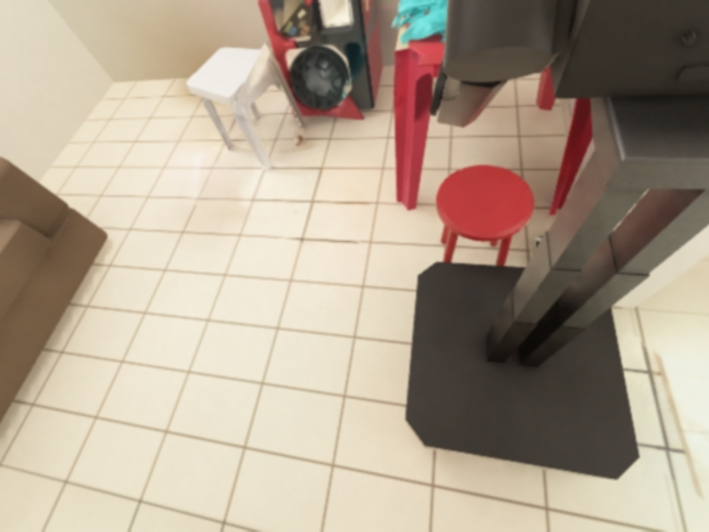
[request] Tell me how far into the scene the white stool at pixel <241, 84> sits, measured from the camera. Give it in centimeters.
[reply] About 165.6 centimetres.
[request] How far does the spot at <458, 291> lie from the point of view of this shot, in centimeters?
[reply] About 119.5 centimetres.
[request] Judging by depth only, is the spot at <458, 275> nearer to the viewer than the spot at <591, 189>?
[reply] Nope.
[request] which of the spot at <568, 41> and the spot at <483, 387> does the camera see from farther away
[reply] The spot at <483, 387>.
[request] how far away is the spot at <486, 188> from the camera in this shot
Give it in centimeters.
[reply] About 115.0 centimetres.
